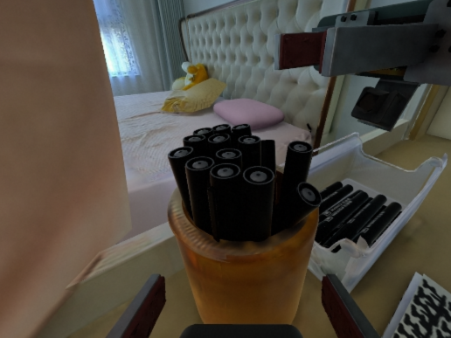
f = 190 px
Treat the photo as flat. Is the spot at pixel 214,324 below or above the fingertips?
below
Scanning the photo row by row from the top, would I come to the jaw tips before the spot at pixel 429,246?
no
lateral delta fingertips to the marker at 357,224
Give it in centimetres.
right: 12.4 cm
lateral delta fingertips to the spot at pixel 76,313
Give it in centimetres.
left: 12.6 cm
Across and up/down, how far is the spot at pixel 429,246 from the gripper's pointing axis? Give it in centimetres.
right: 21.1 cm, down: 3.7 cm
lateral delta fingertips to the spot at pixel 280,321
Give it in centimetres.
right: 2.4 cm
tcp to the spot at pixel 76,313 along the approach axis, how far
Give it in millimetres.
31 mm
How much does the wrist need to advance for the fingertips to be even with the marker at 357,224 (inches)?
4.0 in
